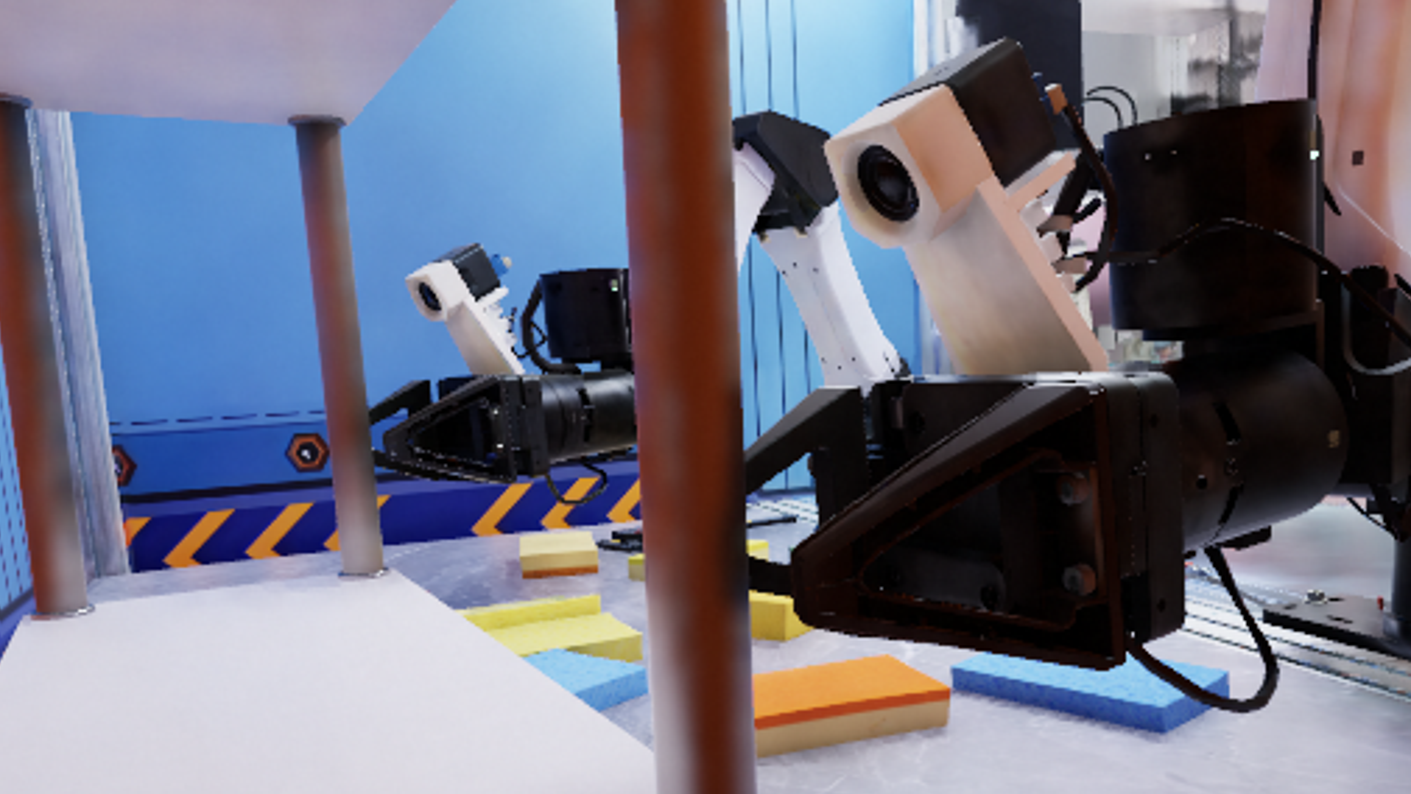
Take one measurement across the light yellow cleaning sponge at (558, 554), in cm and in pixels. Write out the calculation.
True size ≈ 6.8 cm
Edges: (519, 558), (597, 552)
Apparent size = sqrt((597 - 519)^2 + (558 - 552)^2) = 78 px
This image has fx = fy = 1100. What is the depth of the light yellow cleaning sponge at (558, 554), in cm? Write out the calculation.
Depth = focal length * true size / apparent size = 1100 * 6.8 / 78 = 95.9 cm
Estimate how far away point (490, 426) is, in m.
0.678
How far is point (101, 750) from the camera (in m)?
0.367
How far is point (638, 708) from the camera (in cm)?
59.3
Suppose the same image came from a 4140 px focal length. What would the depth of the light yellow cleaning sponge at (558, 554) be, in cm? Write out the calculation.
Depth = focal length * true size / apparent size = 4140 * 6.8 / 78 = 360.9 cm
